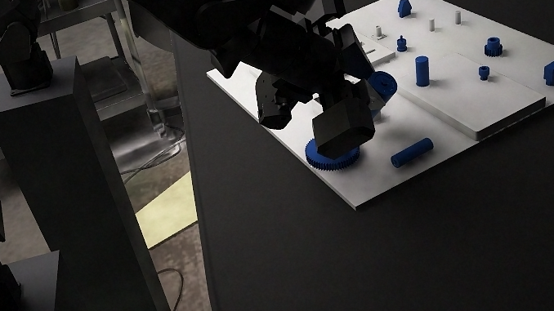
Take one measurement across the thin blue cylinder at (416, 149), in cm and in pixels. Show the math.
Actual size ≈ 5.2 cm
Edges: (392, 163), (432, 141)
Size in the image = √((432 − 392)² + (163 − 141)²) = 46 px
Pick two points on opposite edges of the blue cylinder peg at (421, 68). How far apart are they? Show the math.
Actual size ≈ 4.0 cm
Edges: (421, 55), (423, 87)
Size in the image = √((423 − 421)² + (87 − 55)²) = 32 px
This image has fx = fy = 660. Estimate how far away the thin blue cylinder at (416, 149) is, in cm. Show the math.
Distance = focal length × actual size / size in the image = 660 × 5.2 / 46 = 74.6 cm
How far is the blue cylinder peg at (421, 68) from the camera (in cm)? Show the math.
Distance = focal length × actual size / size in the image = 660 × 4.0 / 32 = 82.5 cm
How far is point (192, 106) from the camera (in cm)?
93.0
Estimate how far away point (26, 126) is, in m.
1.051
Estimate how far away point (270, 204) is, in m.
0.726
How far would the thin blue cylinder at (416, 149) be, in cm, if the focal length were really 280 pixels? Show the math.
Distance = focal length × actual size / size in the image = 280 × 5.2 / 46 = 31.7 cm
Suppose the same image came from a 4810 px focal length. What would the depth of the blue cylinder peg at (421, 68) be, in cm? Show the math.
Distance = focal length × actual size / size in the image = 4810 × 4.0 / 32 = 601.2 cm
